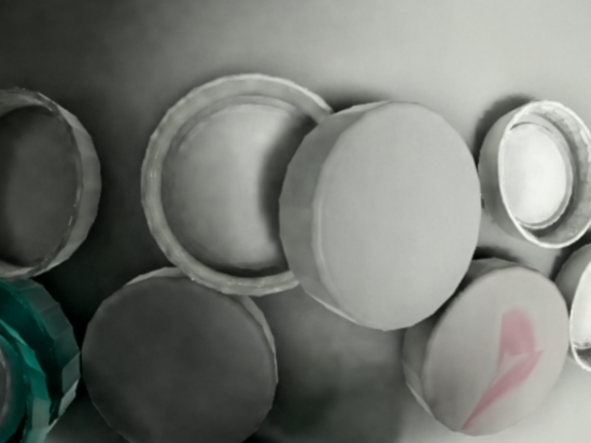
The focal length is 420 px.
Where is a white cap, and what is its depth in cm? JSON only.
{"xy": [359, 223], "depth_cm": 6.2}
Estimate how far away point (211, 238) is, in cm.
8.3
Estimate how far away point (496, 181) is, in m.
0.076
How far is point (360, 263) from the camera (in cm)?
6.3
